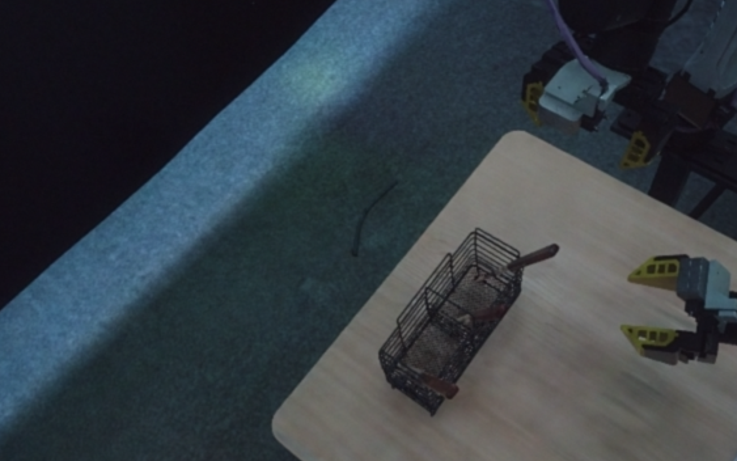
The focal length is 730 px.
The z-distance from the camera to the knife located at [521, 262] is 868 mm.
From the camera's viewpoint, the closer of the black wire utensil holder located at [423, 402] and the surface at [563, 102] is the surface at [563, 102].
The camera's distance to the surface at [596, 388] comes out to 943 mm.
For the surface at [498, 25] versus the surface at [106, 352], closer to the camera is the surface at [106, 352].
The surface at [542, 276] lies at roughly 1027 mm from the camera.
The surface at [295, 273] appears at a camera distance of 1763 mm.
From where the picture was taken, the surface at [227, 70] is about 1761 mm away.
